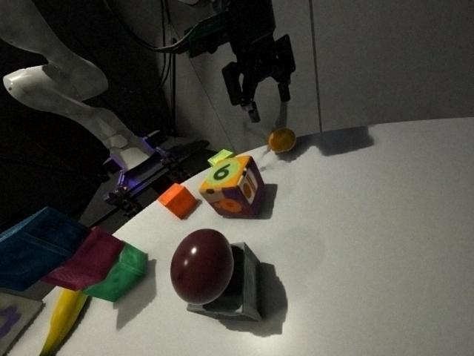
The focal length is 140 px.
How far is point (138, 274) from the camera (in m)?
0.229
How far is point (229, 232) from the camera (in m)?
0.228
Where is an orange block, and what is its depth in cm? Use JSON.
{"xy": [172, 198], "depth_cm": 28.4}
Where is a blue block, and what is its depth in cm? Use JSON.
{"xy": [45, 249], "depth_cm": 14.9}
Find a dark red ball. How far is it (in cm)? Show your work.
Location: (210, 265)
Opposite edges: (170, 266), (233, 266)
Span in pixels = 233 - 170 = 63 px
Real span ≈ 4.8 cm
Distance from the camera = focal length * real span / span in pixels = 140 * 4.8 / 63 = 10.7 cm
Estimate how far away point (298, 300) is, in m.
0.135
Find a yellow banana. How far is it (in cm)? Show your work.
Location: (73, 305)
Opposite edges: (51, 319), (70, 327)
Span in pixels = sqrt((70 - 51)^2 + (327 - 319)^2) = 21 px
Real span ≈ 3.0 cm
Distance from the camera = focal length * real span / span in pixels = 140 * 3.0 / 21 = 20.0 cm
